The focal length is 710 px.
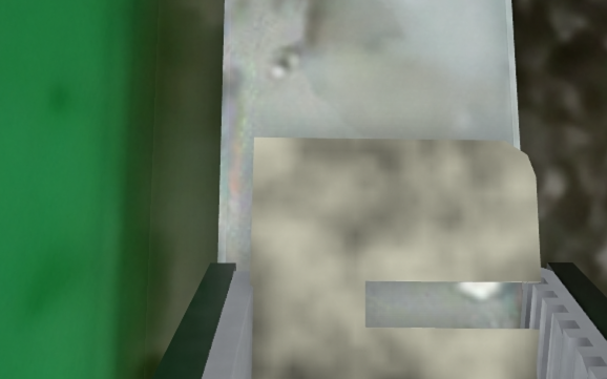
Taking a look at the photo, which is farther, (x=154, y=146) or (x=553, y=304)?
(x=154, y=146)

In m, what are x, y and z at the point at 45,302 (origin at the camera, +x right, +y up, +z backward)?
(-0.042, -0.019, -0.118)

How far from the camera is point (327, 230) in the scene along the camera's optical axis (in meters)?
0.09

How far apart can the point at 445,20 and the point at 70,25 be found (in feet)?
0.22

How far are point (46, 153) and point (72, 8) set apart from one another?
29 mm

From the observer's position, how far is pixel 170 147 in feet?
0.48

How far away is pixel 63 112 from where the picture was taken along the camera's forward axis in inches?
4.96

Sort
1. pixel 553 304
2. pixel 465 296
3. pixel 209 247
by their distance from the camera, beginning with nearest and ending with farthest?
pixel 553 304 → pixel 465 296 → pixel 209 247

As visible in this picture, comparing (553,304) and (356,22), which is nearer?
(553,304)

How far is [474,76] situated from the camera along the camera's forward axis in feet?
0.40

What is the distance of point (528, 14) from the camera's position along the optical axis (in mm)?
148

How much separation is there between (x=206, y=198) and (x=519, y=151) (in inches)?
2.71

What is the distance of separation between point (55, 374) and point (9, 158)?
1.46 inches

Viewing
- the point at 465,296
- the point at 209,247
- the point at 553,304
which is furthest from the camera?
the point at 209,247

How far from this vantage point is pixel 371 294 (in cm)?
11.4

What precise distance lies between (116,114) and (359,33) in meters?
0.05

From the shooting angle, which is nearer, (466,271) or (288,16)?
(466,271)

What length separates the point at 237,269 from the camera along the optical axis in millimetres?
116

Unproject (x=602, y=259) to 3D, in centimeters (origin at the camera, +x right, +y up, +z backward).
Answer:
(5.9, -1.4, -13.8)

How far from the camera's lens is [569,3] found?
148 mm

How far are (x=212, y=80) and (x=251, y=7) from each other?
2.7 cm

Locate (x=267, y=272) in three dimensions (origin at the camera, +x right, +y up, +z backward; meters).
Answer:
(-0.005, -0.011, -0.093)

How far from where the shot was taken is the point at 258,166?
0.312ft
